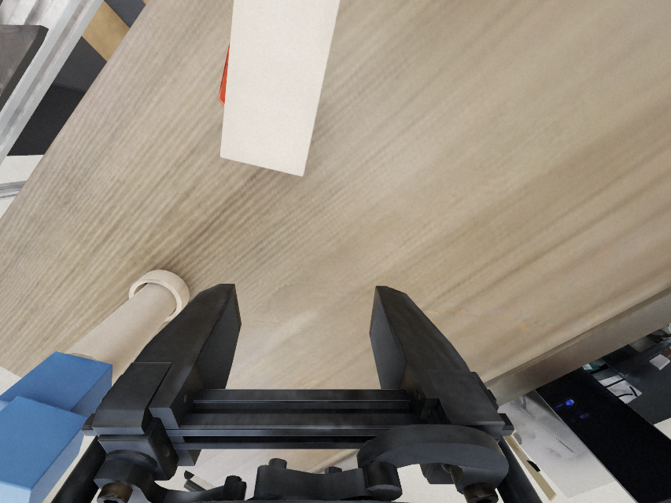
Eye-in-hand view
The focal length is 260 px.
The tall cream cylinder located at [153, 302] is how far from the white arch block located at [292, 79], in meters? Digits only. 0.181
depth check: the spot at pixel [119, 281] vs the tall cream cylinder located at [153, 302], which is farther spot at pixel [119, 281]
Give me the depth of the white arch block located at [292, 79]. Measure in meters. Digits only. 0.078
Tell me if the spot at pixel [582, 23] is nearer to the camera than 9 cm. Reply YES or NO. NO.
